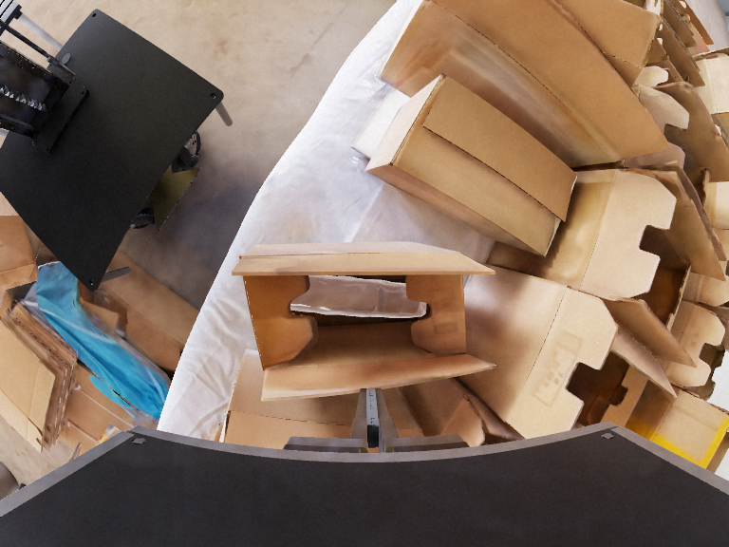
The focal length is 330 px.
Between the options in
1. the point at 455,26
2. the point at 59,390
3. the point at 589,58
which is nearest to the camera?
the point at 589,58

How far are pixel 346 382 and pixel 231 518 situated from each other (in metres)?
0.17

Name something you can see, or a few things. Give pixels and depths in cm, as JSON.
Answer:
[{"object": "brown cardboard box", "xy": [411, 348], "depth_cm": 29.5}]

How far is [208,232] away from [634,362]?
98.8 cm

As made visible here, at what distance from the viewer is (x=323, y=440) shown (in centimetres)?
9.4

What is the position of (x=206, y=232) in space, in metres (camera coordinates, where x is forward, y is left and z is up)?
(0.884, 0.465, 0.122)

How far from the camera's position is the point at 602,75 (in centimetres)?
16.4

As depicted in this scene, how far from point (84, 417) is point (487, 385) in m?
0.81

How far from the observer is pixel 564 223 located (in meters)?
0.29

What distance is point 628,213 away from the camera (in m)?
0.22

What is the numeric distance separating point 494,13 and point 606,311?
0.23 meters

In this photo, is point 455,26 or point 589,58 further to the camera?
point 455,26

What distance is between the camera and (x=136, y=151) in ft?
1.69

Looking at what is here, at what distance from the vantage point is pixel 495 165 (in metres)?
0.25

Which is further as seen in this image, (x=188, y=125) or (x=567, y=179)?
(x=188, y=125)

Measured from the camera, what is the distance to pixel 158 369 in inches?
27.27

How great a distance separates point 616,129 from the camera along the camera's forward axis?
7.92 inches

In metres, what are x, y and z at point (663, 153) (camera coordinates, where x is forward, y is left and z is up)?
(0.207, -0.287, 0.116)
